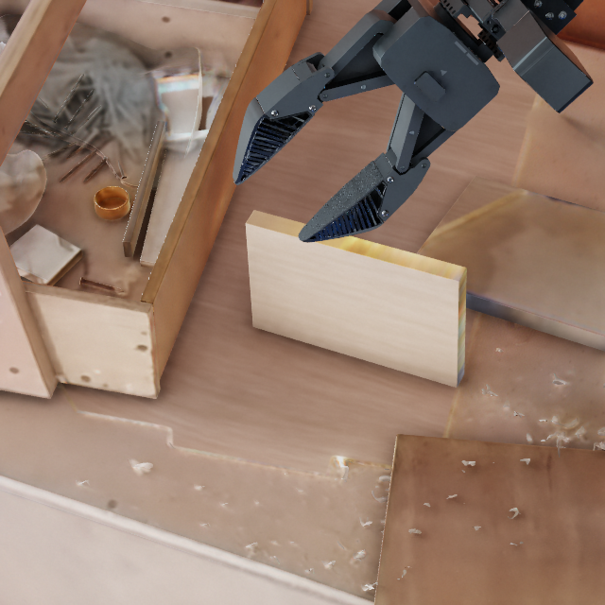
**Question:** how much deeper in the frame is the wooden offcut seen at (359,315) than the surface at (515,17)
Roughly is fine.
**Answer:** 27cm

**Question:** how much deeper in the frame is the orange cylinder seen at (104,199) than the surface at (247,157)
Roughly is fine.
**Answer:** 34cm

**Question:** how much deeper in the frame is the surface at (576,24) than the surface at (596,324)
Roughly is fine.
**Answer:** 27cm

**Question:** Depth of the surface at (185,249) from the viewer? Roughly is fine.
**Answer:** 159cm

**Question:** Tell me how far into the scene the surface at (104,194) sits, measured from the camera. Roughly is fine.
**Answer:** 171cm

**Question:** how far between the surface at (247,157) and the wooden offcut seen at (359,315)
Roughly is fine.
**Answer:** 23cm

**Question:** Tell me the distance from the viewpoint to the surface at (115,295). Roughly is fine.
**Answer:** 164cm

